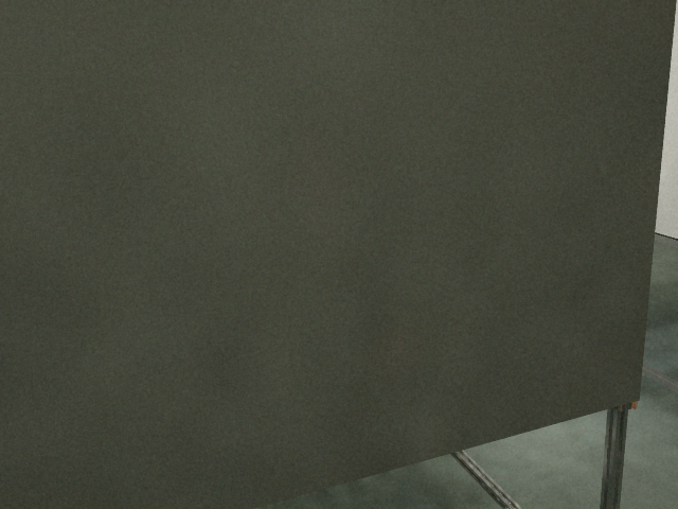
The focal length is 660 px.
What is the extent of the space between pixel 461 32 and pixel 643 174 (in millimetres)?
472

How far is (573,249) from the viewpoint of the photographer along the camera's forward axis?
1219mm

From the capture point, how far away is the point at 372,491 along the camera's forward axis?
227.5 centimetres

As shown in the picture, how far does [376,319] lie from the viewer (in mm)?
1106

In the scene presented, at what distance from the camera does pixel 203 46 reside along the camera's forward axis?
0.897 m

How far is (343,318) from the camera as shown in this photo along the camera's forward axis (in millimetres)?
1083

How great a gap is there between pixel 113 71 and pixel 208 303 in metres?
0.353

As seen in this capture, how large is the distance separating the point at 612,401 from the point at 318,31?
37.49 inches

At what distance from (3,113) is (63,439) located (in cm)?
46.8

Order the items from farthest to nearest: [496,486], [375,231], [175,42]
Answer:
[496,486] > [375,231] > [175,42]

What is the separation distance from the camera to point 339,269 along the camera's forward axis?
1058 mm

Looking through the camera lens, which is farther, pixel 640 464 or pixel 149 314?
pixel 640 464

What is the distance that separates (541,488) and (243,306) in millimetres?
1650

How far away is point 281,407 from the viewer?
1085 millimetres

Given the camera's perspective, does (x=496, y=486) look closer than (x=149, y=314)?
No

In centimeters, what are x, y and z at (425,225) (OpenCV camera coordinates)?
(14.3, -4.8, 109.3)

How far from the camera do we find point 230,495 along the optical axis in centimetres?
109.3

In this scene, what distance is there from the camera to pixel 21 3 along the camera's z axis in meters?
0.809

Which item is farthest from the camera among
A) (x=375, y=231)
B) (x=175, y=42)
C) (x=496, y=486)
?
(x=496, y=486)

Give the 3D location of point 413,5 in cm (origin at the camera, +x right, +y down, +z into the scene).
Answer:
(11.2, -37.1, 98.8)

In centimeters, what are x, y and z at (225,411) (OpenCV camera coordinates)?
(-18.1, 25.0, 105.0)

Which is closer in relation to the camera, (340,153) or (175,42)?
(175,42)

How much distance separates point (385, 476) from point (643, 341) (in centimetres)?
126.2
